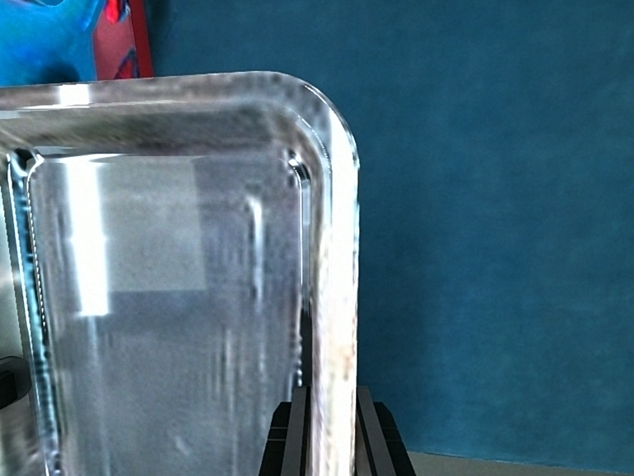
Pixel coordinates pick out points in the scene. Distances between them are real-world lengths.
Point 162,292 and point 351,436 are 10.2 centimetres apart.
Point 125,373 and point 177,256 are 7.2 centimetres apart.
Point 177,321 and point 309,348 are 6.6 centimetres apart.
Between point 177,256 and point 126,90, the greater distance from the camera belongs to point 177,256.
